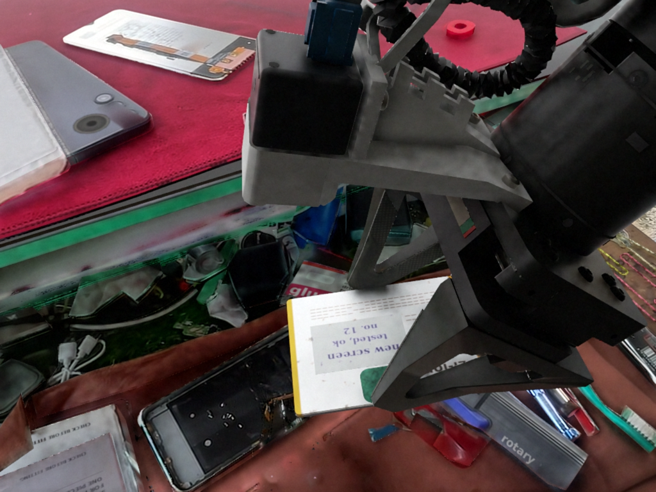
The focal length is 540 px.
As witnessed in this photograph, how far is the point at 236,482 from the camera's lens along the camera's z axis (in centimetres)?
41.0

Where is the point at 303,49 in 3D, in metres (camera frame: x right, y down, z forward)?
(-0.007, -0.057, 0.155)

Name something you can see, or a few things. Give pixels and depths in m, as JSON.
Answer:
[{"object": "white cable", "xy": [71, 352], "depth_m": 0.484}, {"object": "replacement screen", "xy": [211, 55], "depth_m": 0.438}, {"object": "angular grey scrap", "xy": [85, 300], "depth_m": 0.506}]

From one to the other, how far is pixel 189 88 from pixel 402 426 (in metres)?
0.32

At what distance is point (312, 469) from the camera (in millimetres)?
416

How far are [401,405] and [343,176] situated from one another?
0.11 meters

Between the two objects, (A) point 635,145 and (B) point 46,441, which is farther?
(B) point 46,441

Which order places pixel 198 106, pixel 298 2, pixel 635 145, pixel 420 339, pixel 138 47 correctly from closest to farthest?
pixel 635 145 → pixel 420 339 → pixel 198 106 → pixel 138 47 → pixel 298 2

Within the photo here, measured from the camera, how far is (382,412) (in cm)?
44.8

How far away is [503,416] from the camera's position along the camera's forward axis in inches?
16.40

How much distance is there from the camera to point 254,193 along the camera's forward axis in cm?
16.6

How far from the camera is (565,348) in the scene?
0.18m

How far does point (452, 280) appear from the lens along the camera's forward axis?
17.1 cm

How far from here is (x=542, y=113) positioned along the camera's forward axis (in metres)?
0.17

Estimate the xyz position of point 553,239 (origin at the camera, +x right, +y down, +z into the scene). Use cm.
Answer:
(7.5, -0.2, 17.8)

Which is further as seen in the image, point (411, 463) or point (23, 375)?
point (23, 375)

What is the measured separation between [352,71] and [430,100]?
28mm

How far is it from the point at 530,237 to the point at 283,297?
0.38 m
